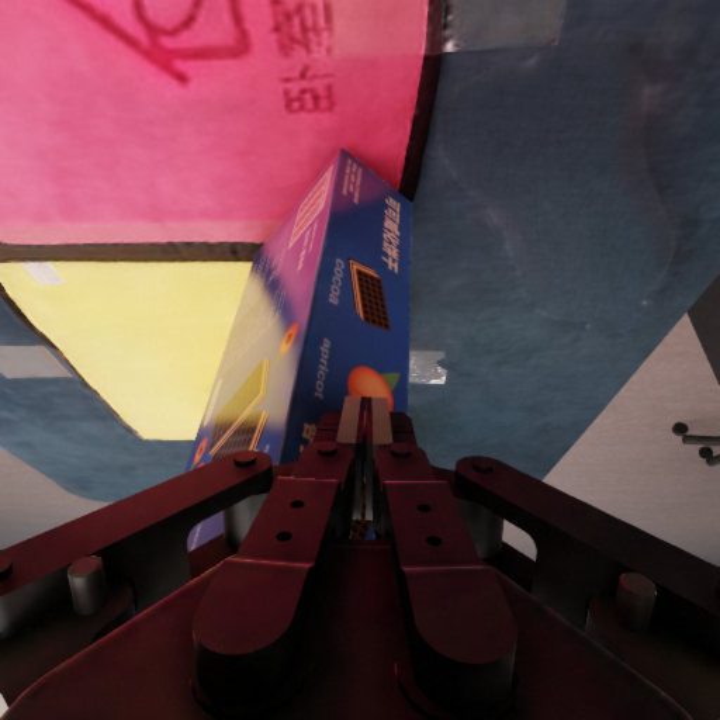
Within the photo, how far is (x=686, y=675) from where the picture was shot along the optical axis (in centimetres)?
6.8

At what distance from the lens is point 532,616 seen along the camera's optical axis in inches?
2.74

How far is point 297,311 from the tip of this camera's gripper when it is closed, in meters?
0.06

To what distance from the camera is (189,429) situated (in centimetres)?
55.8

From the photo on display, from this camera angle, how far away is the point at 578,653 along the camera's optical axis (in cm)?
6.4

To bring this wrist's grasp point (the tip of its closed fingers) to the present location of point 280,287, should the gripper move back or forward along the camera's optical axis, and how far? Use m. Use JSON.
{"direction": "forward", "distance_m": 0.076}

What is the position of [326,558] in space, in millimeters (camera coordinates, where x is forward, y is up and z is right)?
(81, -33, -5)

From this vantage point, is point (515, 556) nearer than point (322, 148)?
Yes

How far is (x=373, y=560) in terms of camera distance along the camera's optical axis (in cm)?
8.1

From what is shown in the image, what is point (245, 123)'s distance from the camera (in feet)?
0.82

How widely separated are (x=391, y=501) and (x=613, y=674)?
0.04m

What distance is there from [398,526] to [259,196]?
24.9cm

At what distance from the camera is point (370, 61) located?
0.22m

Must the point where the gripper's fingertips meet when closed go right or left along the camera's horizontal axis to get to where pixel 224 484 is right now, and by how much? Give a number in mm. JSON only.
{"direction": "left", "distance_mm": 30}

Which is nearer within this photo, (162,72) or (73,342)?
(162,72)

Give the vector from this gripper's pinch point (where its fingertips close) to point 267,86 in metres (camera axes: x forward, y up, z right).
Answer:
(0.079, 0.154, -0.046)

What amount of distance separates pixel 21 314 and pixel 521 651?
0.43 meters

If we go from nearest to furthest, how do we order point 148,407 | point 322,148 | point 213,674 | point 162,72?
1. point 213,674
2. point 162,72
3. point 322,148
4. point 148,407

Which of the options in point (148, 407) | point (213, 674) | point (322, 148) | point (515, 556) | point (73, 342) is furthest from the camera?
point (148, 407)

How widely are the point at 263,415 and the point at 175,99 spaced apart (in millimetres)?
171

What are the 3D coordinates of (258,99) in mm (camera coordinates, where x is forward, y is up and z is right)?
(238, 127, -50)

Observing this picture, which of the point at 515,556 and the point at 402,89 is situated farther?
the point at 402,89

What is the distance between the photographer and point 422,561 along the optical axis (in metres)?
0.07

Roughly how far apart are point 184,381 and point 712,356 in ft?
1.70

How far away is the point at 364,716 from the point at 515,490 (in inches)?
2.22

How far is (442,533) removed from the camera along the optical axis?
3.07 inches

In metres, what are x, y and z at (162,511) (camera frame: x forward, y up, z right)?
(0.092, -0.028, -0.037)
